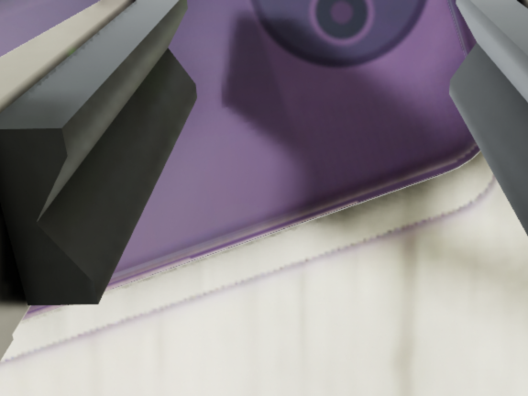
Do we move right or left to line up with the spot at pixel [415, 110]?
right
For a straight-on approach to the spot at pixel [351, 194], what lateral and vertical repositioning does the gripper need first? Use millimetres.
7 mm to the right / 39 mm down
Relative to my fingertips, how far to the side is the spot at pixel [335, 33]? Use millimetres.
3 mm to the right
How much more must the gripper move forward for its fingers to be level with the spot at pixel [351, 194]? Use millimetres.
12 mm
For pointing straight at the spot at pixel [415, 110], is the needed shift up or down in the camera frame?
down
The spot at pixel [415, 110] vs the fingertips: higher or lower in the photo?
lower
